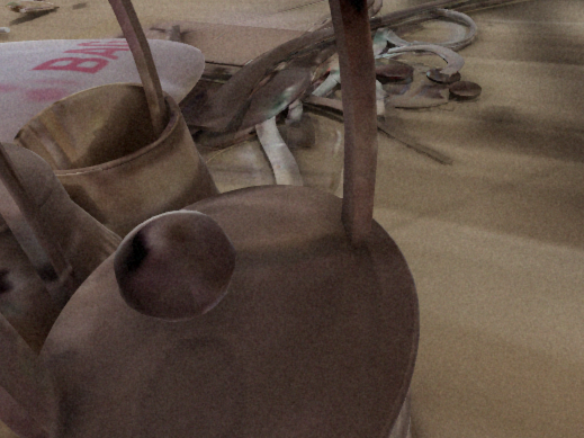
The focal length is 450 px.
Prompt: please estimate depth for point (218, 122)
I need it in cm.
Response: 35.6 cm, roughly.

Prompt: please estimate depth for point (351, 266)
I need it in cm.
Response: 11.9 cm, roughly.

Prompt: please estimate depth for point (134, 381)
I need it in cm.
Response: 10.3 cm, roughly.

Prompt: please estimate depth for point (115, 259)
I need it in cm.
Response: 9.0 cm, roughly.

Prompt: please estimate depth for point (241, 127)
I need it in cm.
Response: 36.7 cm, roughly.

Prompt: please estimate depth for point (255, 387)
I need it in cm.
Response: 10.0 cm, roughly.

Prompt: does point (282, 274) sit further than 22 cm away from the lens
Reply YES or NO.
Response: NO

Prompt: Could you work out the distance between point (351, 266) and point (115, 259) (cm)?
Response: That's roughly 5.8 cm.

